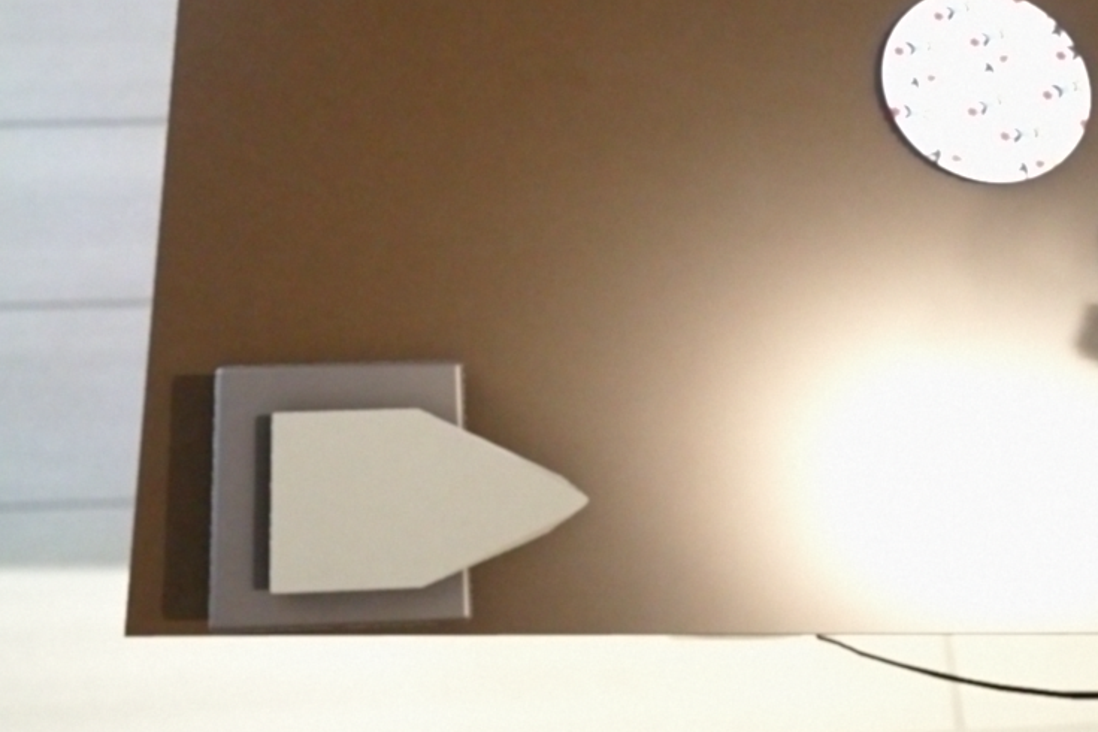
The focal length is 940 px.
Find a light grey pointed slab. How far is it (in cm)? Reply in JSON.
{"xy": [416, 502], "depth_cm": 35.2}
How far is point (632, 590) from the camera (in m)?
0.398
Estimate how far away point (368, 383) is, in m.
0.375
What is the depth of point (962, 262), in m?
0.439
